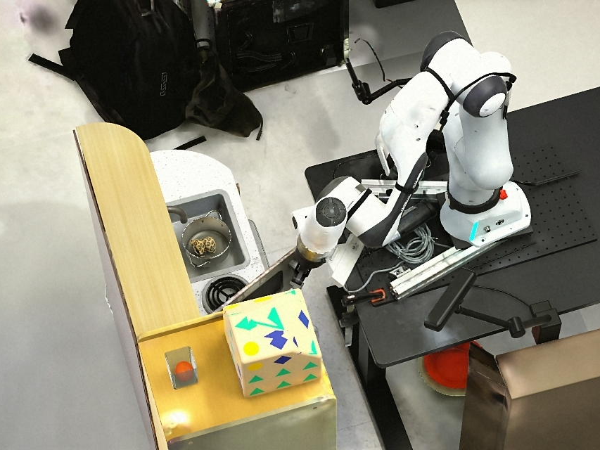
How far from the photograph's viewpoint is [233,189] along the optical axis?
16.280 ft

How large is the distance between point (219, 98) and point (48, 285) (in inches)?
29.77

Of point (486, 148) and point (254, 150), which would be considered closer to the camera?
point (486, 148)

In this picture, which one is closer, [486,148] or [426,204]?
[486,148]

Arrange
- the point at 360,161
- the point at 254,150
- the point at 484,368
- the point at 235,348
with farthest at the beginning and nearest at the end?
the point at 254,150 > the point at 360,161 > the point at 484,368 > the point at 235,348

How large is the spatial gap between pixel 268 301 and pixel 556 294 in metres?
0.867

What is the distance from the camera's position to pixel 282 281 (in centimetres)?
446.0

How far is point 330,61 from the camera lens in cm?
579.9

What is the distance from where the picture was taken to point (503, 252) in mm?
4674

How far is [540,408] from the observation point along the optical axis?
4.595 m

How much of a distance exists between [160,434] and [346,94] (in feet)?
5.724

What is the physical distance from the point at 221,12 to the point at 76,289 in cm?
90.9

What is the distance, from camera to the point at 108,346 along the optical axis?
536.7cm

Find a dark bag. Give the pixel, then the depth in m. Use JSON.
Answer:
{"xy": [235, 116], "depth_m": 5.685}

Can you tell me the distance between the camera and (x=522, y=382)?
14.836ft

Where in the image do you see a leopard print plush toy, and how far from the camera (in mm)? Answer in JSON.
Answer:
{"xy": [208, 246], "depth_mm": 4912}

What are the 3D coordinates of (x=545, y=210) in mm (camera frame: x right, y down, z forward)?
(620, -36, 4735)

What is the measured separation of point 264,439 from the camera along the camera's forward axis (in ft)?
13.802

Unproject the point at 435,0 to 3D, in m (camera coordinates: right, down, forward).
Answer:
(0.434, -0.719, 5.997)

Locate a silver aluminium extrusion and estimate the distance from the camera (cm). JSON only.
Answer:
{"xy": [437, 264], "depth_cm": 462.7}
